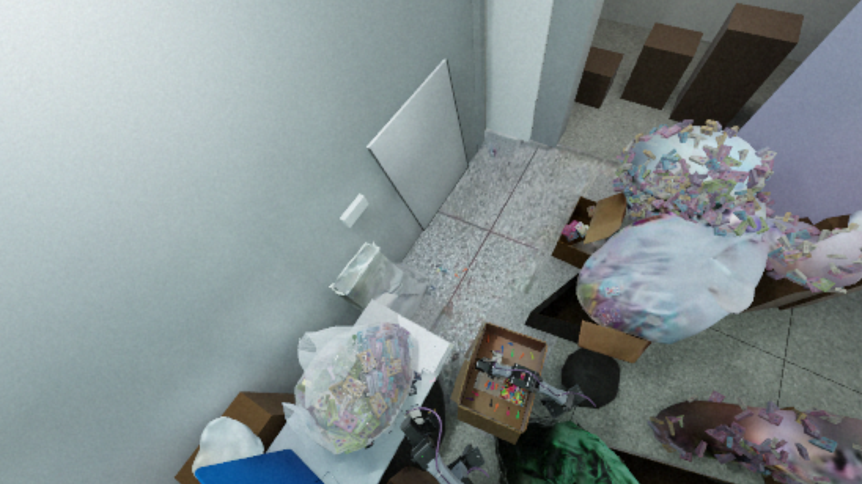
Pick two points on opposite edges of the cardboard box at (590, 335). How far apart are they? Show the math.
Actual size: about 64.2 cm
Endpoints: (548, 297), (614, 358)
Size in the image = sqrt((614 - 548)^2 + (358 - 297)^2) = 90 px
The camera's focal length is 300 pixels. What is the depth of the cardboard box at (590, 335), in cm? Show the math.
Distance = focal length * actual size / size in the image = 300 * 64.2 / 90 = 214.0 cm
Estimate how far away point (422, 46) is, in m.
1.777
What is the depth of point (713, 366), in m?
2.230
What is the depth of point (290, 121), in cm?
126.2
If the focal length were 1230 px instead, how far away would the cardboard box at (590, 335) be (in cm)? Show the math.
Distance = focal length * actual size / size in the image = 1230 * 64.2 / 90 = 877.4 cm
